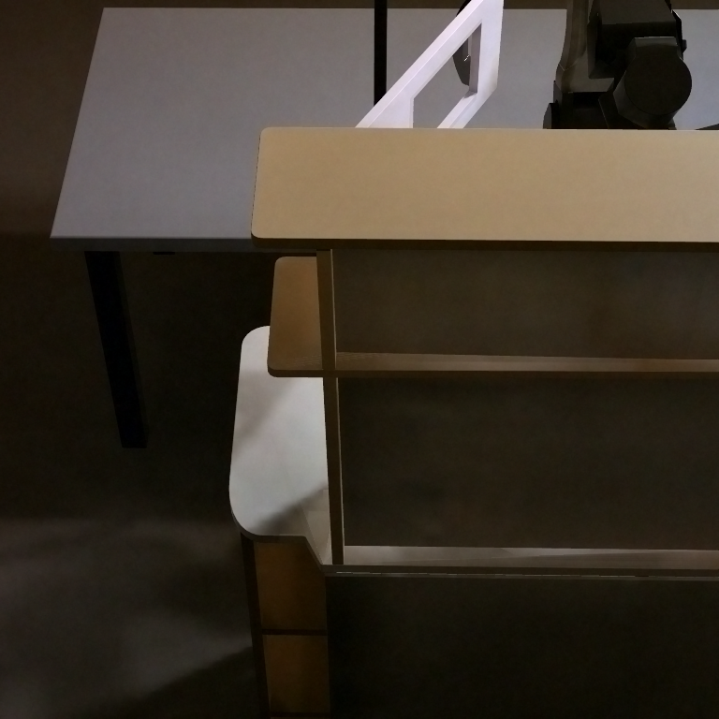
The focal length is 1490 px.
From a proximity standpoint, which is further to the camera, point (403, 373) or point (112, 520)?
point (112, 520)

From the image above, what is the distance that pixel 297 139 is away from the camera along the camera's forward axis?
1.120 meters

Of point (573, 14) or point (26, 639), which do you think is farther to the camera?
point (26, 639)

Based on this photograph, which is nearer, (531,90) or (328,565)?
(328,565)

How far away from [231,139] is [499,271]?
2.994ft

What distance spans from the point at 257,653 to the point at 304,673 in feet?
0.461

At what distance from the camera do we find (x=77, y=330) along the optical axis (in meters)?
2.304

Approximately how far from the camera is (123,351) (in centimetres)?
199.4

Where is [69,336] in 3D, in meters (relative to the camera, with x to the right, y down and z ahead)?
(-0.446, -0.035, 2.296)

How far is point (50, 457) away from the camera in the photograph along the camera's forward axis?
213.5 centimetres

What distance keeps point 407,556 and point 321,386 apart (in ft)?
0.725

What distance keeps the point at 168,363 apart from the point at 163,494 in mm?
249

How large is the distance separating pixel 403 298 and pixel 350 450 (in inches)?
7.65

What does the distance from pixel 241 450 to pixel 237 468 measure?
0.022 meters

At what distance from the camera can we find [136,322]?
2.316 m

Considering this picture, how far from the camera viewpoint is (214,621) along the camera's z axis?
1949 mm

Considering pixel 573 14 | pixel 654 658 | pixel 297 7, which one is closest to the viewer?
pixel 654 658

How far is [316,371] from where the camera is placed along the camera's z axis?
3.763 ft

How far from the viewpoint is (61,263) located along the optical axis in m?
2.405

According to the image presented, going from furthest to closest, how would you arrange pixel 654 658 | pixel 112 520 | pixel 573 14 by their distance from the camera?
pixel 112 520, pixel 573 14, pixel 654 658

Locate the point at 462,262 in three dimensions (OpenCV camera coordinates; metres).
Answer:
(0.075, -0.070, 1.083)

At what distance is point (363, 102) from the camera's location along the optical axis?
198.2cm

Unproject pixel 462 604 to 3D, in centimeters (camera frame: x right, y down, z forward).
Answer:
(9.5, 22.6, 137.7)
